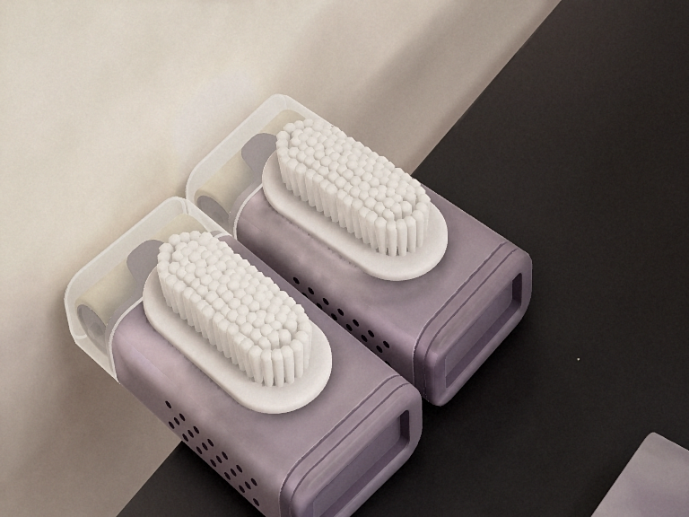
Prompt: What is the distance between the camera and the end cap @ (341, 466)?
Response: 798 millimeters

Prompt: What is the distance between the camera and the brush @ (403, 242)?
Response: 844 millimeters

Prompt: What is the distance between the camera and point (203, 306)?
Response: 812 millimeters

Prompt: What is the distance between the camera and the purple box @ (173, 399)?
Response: 824 millimeters

